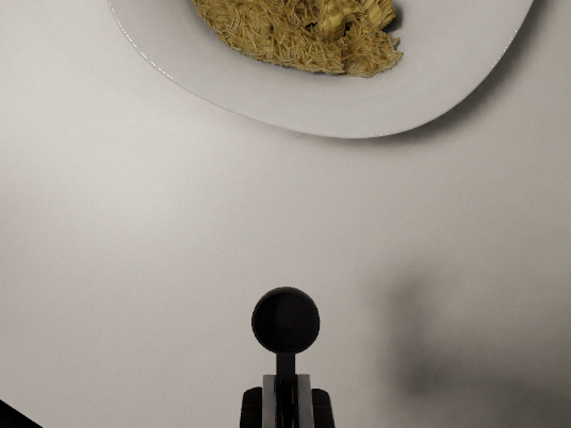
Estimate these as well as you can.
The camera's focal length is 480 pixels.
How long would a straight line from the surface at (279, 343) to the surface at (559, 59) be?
Roughly 22.1 cm

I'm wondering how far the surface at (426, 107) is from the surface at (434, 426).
Roughly 19.8 cm

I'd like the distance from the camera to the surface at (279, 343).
Roughly 17.7 cm

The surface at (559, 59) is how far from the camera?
Roughly 26.6 cm

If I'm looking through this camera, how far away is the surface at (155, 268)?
Roughly 29.6 cm

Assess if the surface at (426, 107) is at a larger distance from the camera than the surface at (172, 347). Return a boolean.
False

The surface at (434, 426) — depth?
Roughly 30.2 cm

